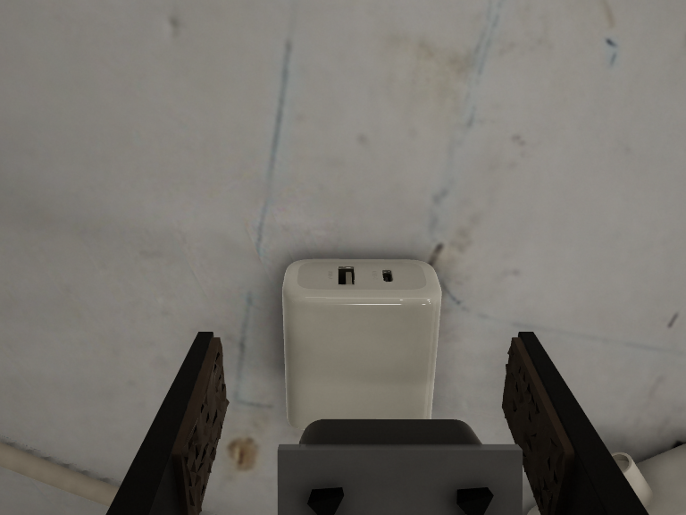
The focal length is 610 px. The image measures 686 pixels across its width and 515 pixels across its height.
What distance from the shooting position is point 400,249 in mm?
199

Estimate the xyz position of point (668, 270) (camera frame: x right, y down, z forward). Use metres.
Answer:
(0.107, 0.004, 0.203)

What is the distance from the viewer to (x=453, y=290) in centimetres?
20.5

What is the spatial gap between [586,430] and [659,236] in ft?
0.305

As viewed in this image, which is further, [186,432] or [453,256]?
[453,256]

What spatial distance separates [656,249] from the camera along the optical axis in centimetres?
19.9

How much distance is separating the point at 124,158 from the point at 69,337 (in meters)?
0.069

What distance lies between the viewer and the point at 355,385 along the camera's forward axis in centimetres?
18.7

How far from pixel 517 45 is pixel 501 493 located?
0.139 metres

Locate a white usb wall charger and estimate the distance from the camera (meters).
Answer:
(392, 323), 0.178 meters

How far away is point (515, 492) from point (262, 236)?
0.460ft

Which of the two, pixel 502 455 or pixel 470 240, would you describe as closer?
pixel 502 455

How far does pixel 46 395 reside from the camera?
0.222 m

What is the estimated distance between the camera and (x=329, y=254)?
19.9 centimetres

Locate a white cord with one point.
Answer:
(77, 479)

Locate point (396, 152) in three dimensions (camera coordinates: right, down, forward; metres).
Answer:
(0.016, -0.032, 0.185)

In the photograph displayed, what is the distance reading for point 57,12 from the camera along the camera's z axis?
0.168 meters

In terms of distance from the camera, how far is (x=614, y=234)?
0.197 meters

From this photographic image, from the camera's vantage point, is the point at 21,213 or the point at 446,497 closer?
the point at 446,497
